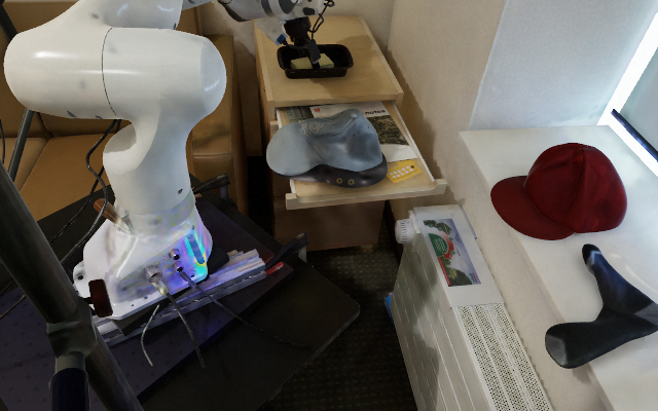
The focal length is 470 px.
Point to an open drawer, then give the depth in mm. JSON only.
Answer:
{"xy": [307, 190], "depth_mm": 1114}

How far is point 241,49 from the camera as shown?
1772 millimetres

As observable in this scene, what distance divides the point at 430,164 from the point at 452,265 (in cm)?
45.2

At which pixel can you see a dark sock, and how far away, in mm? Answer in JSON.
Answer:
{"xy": [620, 307], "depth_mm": 795}

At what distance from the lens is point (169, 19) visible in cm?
64.4

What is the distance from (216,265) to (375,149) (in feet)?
1.680

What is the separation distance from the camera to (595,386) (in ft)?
2.394

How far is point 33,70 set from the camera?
532 mm

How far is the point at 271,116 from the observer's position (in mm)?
1346

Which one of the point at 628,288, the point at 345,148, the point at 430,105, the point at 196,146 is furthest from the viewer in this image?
the point at 430,105

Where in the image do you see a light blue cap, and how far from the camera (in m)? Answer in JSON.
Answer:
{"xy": [297, 145], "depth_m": 1.132}

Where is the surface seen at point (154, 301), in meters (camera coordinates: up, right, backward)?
(-0.150, -0.272, -0.739)

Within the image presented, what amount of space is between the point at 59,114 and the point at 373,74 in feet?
3.370

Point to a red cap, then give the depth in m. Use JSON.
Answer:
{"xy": [555, 212], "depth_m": 0.944}

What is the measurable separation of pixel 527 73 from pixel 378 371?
3.294 feet

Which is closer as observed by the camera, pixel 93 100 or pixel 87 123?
pixel 93 100

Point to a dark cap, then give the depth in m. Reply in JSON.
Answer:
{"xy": [362, 177], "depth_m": 1.119}

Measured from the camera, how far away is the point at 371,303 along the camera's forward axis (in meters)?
1.726

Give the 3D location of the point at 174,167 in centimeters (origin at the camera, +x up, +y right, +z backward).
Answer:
(5.2, -21.5, -65.7)

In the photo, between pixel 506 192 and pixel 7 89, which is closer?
pixel 506 192

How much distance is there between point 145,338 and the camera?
75.8 centimetres

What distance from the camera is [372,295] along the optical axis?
5.748 feet
